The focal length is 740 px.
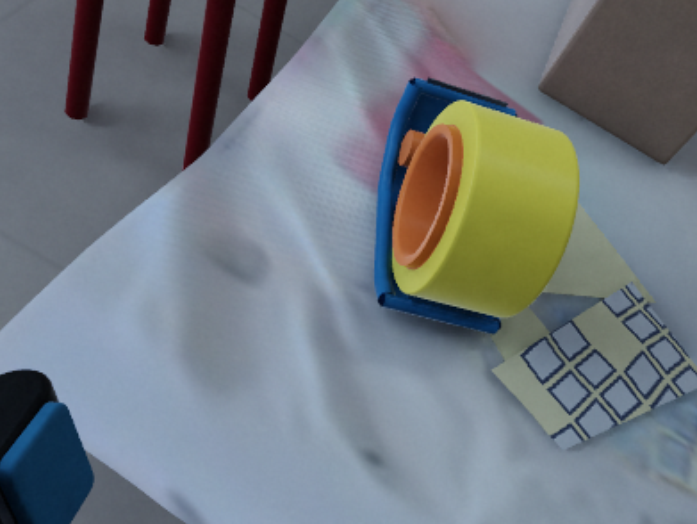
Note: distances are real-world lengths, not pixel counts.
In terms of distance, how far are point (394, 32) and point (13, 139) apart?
2.022 ft

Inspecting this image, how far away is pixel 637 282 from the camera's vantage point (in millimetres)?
484

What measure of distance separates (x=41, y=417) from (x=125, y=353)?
218 mm

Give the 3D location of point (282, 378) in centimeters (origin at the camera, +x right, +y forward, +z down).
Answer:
(-3.2, 35.9, 5.7)

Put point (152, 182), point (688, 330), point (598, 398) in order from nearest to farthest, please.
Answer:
point (598, 398), point (688, 330), point (152, 182)

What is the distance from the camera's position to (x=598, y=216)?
0.511 metres

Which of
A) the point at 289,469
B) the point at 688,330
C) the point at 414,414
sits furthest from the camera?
the point at 688,330

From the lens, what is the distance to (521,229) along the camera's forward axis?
13.28 inches

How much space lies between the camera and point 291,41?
1.252 meters

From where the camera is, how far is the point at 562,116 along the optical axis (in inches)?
22.15

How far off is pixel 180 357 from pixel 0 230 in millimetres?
629

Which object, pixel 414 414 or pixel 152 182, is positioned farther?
pixel 152 182

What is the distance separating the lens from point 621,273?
1.587 feet

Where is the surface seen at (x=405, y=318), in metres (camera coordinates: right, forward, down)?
(0.031, 0.406, 0.031)

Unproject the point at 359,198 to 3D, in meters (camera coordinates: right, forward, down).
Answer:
(0.006, 0.444, -0.038)

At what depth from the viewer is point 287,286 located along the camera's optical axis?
391 millimetres

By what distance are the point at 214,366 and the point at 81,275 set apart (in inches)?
3.07

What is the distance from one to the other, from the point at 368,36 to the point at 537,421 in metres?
0.297

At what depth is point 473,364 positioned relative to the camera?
0.404m

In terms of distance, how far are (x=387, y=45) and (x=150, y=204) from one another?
0.236 metres

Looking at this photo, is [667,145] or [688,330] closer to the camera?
[688,330]

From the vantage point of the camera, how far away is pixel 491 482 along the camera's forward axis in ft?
1.204

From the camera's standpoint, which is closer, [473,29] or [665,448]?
[665,448]
